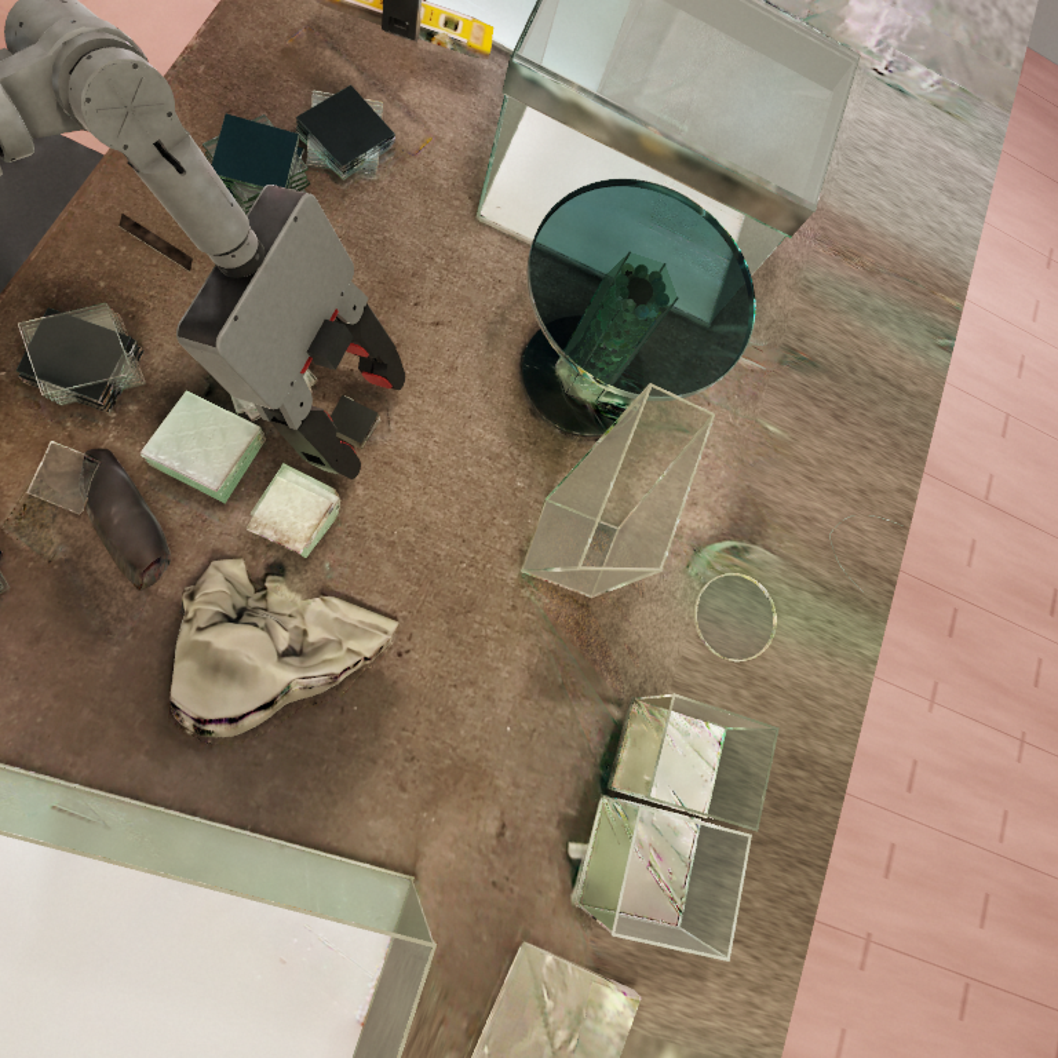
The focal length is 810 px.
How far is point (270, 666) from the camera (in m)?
0.899
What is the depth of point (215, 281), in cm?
70.2
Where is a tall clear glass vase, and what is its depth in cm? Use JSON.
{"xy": [601, 500], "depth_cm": 75.7}
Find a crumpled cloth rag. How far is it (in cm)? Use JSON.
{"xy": [218, 664], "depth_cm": 88.7}
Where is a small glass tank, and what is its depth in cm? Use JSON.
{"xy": [650, 871], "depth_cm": 99.6}
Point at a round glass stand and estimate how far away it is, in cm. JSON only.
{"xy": [635, 248], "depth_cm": 89.0}
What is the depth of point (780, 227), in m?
0.963
